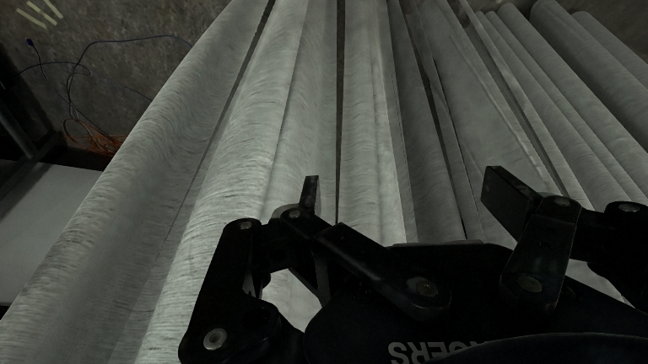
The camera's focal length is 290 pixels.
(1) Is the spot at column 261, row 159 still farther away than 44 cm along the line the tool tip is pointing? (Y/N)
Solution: N
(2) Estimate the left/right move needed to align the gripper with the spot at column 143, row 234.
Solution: 31.1 cm to the left
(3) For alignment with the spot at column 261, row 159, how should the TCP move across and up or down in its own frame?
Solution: 12.9 cm to the left, 6.9 cm down
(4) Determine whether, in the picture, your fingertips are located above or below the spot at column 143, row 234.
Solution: above
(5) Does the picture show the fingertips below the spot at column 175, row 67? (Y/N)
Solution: Y
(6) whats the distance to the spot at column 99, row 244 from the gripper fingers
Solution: 36.9 cm
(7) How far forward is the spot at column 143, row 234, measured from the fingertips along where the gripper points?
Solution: 19.5 cm
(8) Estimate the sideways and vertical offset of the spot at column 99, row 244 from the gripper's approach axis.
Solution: 31.4 cm to the left, 14.9 cm down
